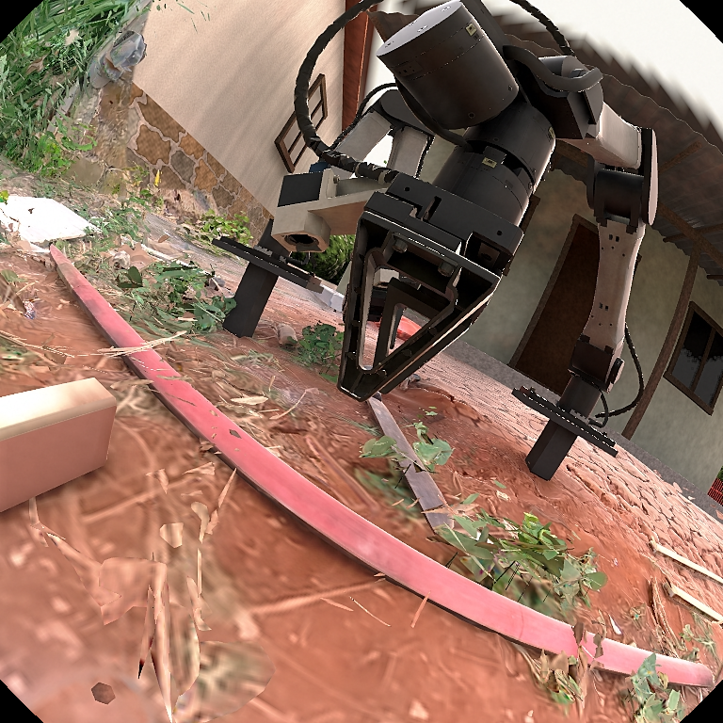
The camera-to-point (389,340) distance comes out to 8.7 inches.
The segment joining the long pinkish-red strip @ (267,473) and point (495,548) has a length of 6.3 inches.
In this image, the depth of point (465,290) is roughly 5.3 inches.
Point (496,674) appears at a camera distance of 4.5 inches.
